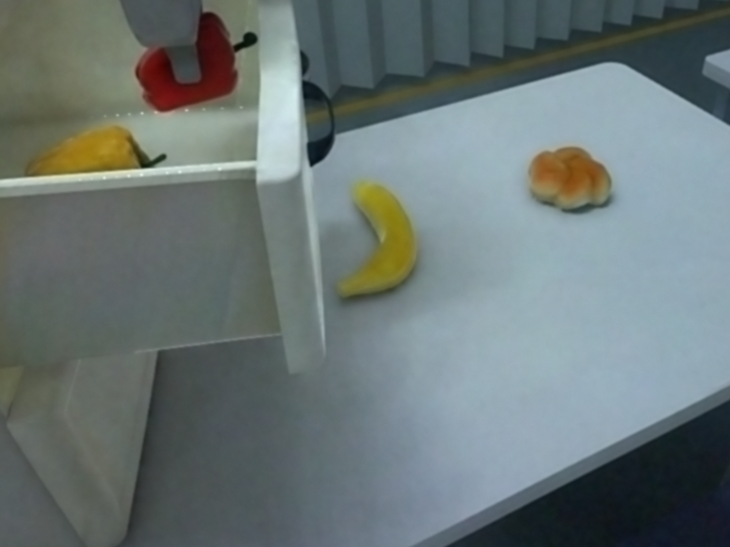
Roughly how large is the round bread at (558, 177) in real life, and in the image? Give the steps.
Actual size ≈ 9.5 cm
Edge pixels: (530, 177), (610, 177)
Size in pixels = 610 - 530 = 80 px
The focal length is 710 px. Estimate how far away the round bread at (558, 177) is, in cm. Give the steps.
Distance from the camera = focal length * actual size / size in pixels = 710 * 9.5 / 80 = 84.3 cm
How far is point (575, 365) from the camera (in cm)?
66.4
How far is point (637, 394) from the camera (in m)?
0.636
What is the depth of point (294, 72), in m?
0.459
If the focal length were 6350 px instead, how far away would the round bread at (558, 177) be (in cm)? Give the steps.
Distance from the camera = focal length * actual size / size in pixels = 6350 * 9.5 / 80 = 754.1 cm
